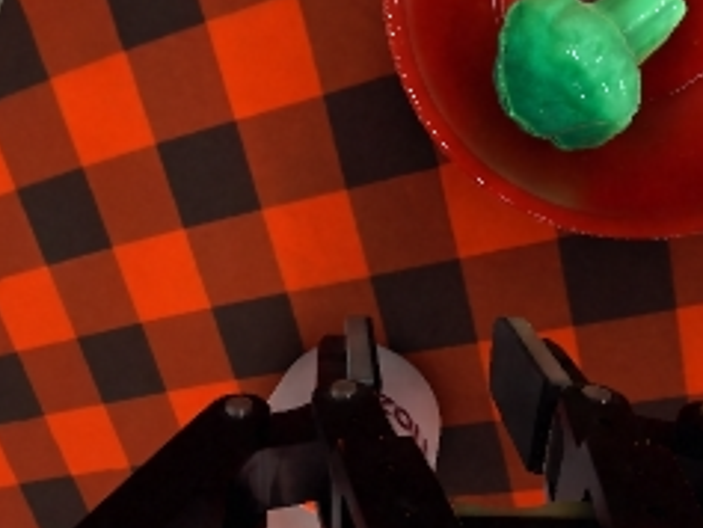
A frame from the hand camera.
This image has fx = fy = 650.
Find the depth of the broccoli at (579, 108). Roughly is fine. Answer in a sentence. The camera is 22cm from the broccoli at (579, 108).
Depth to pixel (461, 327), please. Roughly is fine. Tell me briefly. 30cm.
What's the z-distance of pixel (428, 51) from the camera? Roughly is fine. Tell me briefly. Somewhere near 23cm.
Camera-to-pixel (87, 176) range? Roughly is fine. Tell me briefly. Maybe 31cm.
